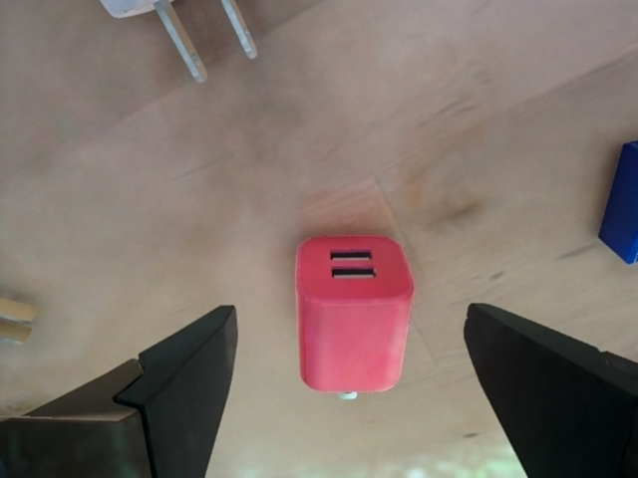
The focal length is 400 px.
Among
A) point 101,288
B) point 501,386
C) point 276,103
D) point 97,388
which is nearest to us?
point 97,388

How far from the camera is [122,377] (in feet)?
0.21

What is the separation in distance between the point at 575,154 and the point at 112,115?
13.3 cm

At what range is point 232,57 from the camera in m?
0.10

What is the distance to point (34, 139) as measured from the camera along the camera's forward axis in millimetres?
113

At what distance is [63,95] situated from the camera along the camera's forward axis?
106mm

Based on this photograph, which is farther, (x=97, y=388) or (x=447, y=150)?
(x=447, y=150)

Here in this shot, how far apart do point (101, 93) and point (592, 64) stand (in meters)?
0.13

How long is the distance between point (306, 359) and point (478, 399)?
0.350ft

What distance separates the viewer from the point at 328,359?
11.6 centimetres

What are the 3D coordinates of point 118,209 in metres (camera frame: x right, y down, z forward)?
(-0.063, -0.009, 0.125)

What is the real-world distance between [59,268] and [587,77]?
0.564 ft

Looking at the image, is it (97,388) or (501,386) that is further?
(501,386)

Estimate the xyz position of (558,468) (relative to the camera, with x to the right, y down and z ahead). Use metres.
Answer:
(0.043, 0.041, 0.072)

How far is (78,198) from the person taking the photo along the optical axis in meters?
0.12

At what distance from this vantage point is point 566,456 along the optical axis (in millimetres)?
70

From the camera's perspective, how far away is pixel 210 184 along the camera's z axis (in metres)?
0.12
